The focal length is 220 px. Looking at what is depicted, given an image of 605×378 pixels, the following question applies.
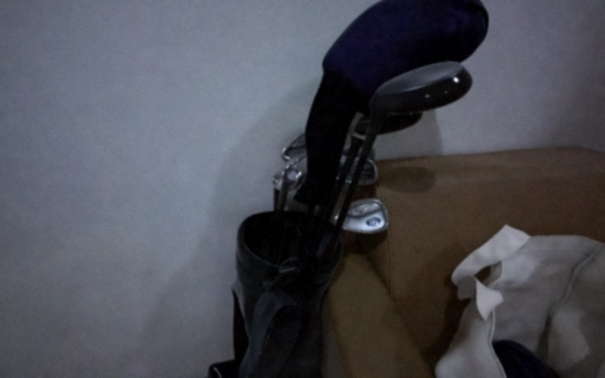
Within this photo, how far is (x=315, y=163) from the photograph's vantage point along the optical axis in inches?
11.53

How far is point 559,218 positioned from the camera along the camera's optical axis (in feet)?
1.29

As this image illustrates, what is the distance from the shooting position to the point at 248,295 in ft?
1.09

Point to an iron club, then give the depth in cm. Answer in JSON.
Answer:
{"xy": [285, 172], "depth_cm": 33.7}

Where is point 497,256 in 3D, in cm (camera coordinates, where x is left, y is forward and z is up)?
(-27.9, 31.5, -9.7)

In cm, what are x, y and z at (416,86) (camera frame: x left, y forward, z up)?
(-10.8, 20.9, 9.8)

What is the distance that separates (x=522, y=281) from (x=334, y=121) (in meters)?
0.41

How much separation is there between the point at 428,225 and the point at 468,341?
0.573 feet

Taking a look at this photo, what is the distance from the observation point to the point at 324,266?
1.040ft

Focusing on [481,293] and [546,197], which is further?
[546,197]

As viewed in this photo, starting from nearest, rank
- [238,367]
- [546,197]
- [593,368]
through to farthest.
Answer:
1. [593,368]
2. [546,197]
3. [238,367]

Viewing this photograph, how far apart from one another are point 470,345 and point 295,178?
0.29 m

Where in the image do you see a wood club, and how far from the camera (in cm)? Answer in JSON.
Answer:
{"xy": [451, 83], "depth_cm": 20.4}

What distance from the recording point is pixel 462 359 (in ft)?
0.78

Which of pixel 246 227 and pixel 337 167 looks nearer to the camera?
pixel 337 167

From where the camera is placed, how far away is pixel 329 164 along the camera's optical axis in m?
0.30

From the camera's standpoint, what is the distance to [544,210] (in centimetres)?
39.2

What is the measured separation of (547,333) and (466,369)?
355 mm

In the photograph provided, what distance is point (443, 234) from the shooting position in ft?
1.24
